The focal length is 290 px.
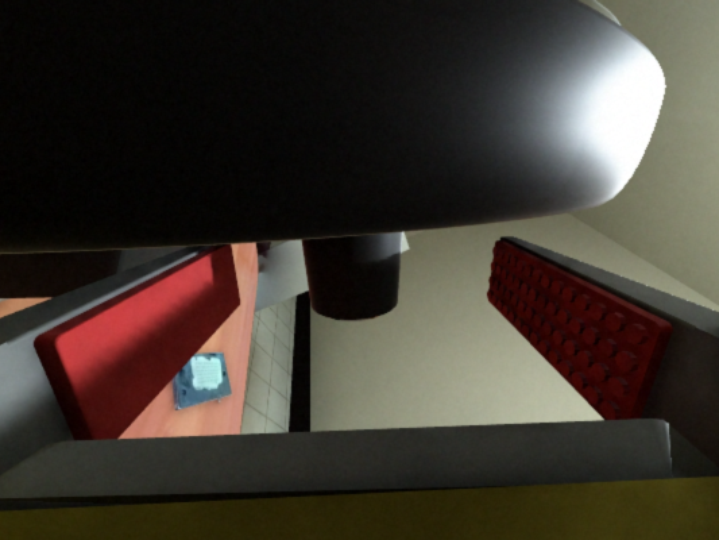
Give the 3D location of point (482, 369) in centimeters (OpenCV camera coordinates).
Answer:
(73.5, 58.1, 166.8)

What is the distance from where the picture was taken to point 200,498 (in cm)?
2.1

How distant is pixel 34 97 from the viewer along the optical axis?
23 millimetres

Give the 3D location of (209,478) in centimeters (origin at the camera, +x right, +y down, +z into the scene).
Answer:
(-1.0, 1.5, 2.1)

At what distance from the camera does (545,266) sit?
6.7 cm

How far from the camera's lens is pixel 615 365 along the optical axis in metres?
0.05

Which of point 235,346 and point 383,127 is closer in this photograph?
point 383,127

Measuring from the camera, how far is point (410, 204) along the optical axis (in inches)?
1.32

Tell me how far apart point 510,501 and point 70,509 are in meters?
0.03

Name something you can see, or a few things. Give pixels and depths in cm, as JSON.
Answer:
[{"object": "blue-grey rectangular block", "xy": [200, 370], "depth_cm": 35.3}]

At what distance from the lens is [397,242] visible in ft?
0.29

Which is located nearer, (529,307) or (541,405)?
(529,307)

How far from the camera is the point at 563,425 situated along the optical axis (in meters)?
0.02

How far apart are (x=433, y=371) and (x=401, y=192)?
191.5 centimetres

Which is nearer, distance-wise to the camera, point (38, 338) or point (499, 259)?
point (38, 338)

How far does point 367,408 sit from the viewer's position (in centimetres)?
177.5
